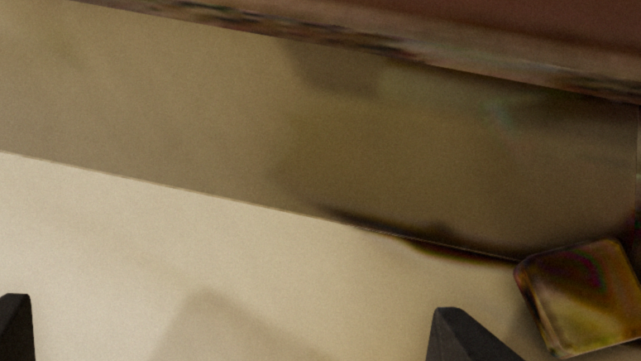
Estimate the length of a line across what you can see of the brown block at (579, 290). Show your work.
Actual span ≈ 1.5 cm
Opposite edges: (567, 245), (596, 350)
Span in pixels = √((596 - 567)² + (350 - 245)²) = 109 px
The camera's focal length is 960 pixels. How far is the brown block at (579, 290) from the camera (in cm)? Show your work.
Depth = focal length · actual span / span in pixels = 960 · 1.5 / 109 = 13.2 cm
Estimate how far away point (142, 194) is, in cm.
15.2
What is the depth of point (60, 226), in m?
0.150
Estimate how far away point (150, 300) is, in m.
0.145
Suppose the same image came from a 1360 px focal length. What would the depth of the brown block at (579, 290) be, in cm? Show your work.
Depth = focal length · actual span / span in pixels = 1360 · 1.5 / 109 = 18.7 cm
